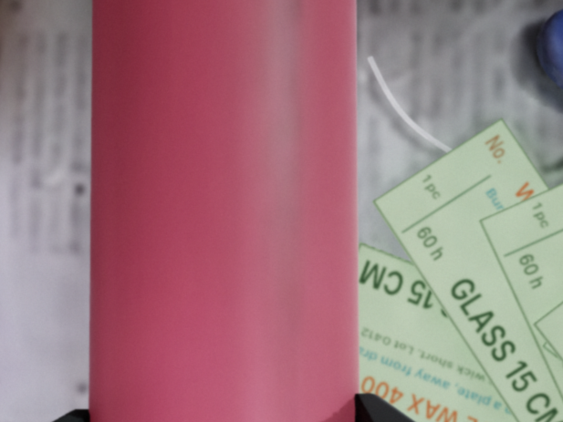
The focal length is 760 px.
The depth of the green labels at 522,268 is 0.181 meters.
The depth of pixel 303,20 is 0.088 meters.
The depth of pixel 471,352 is 0.181 meters.
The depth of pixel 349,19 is 0.095 meters.
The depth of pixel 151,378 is 0.084 meters.
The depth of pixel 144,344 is 0.084 meters.
